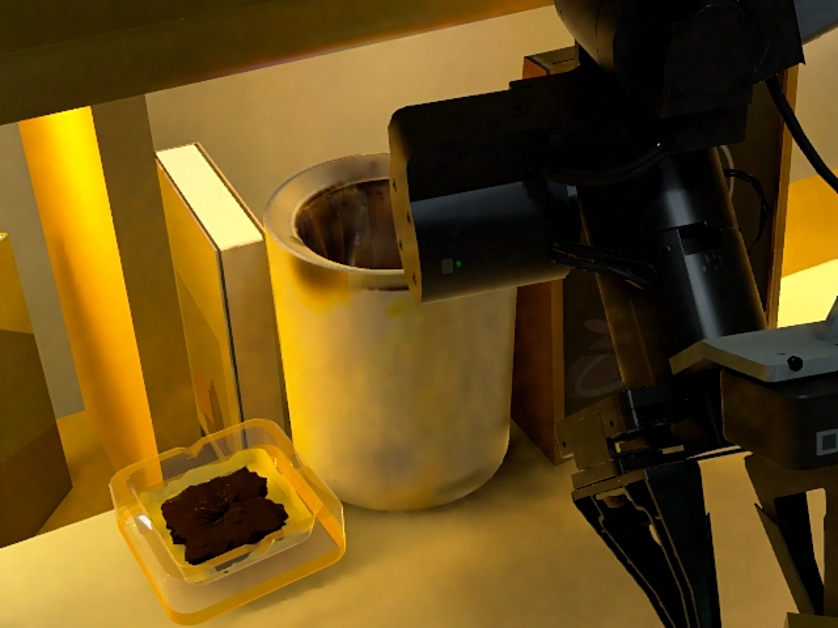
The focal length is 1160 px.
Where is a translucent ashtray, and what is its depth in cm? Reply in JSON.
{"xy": [255, 510], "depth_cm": 60.0}
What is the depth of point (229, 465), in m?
0.644
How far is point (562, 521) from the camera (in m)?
0.628
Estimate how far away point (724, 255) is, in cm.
42.0
